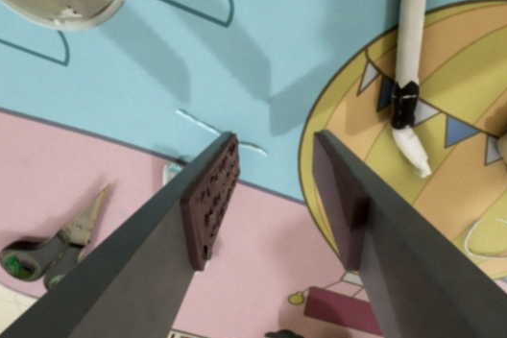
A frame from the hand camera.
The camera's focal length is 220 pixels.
Input: Please find the distance between the scissors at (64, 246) and the gripper's fingertips. (in inches)
Output: 6.3 in
Input: What is the projected distance from the fingertips to the surface at (9, 167) along the approach direction (inches)?
Output: 1.1 in
Input: Up or down from the gripper's aim in the wrist cam: how far to the surface at (9, 167) (inches)?
Output: 0.8 in down
Input: Identify whether the surface at (325, 257) is left or right of the gripper in the image.
Output: Right
Input: Is the gripper going to be short of the surface at (325, 257) even after moving 3 in in the direction it points?
Output: Nope
